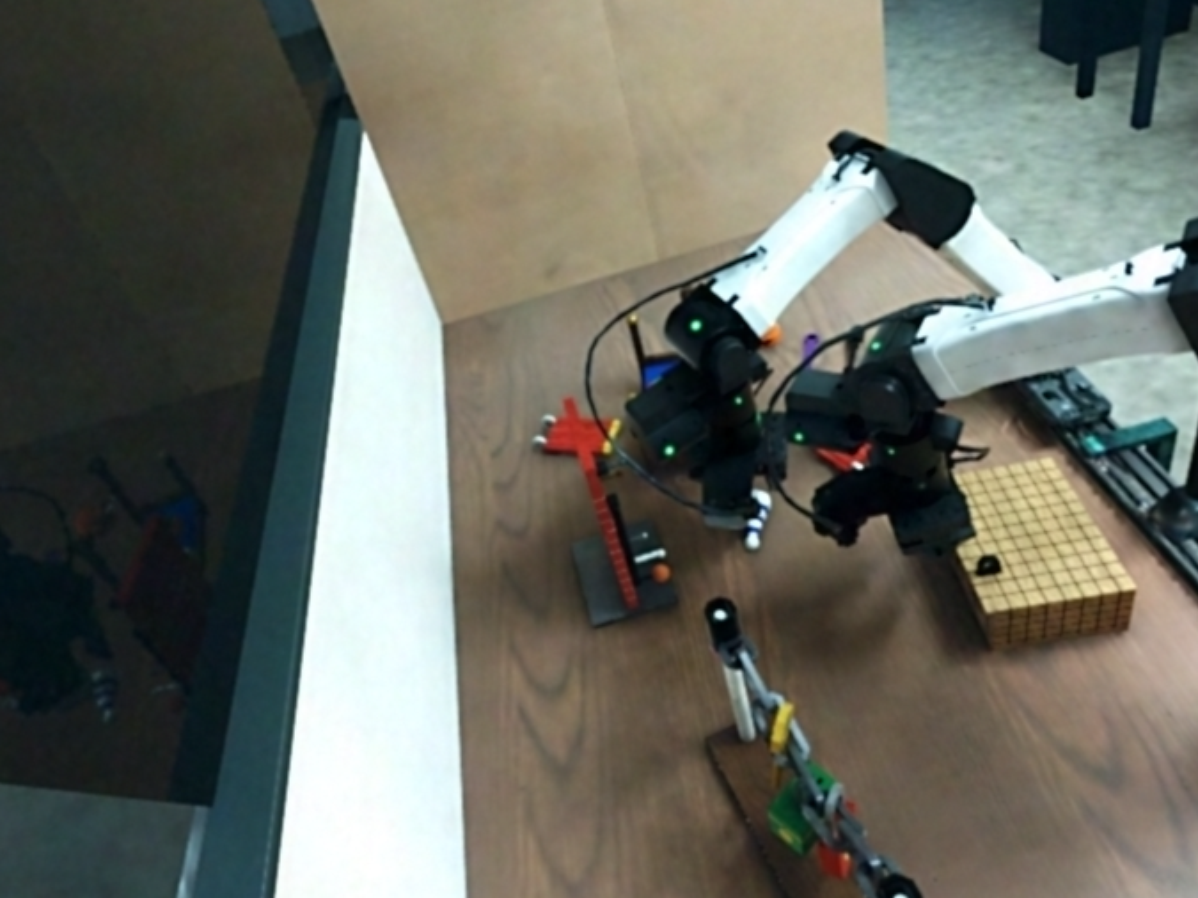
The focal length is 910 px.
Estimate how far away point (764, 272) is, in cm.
84.1
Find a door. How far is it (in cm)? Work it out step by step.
Location: (634, 574)
Endpoints: (568, 397), (636, 615)
Span in pixels = √((636 − 568)² + (615 − 397)²) = 228 px
Actual span ≈ 26.1 cm
Distance from the camera = focal length × actual span / span in pixels = 910 × 26.1 / 228 = 104.2 cm
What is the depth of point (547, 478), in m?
1.24
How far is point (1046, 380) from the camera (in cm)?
108.8
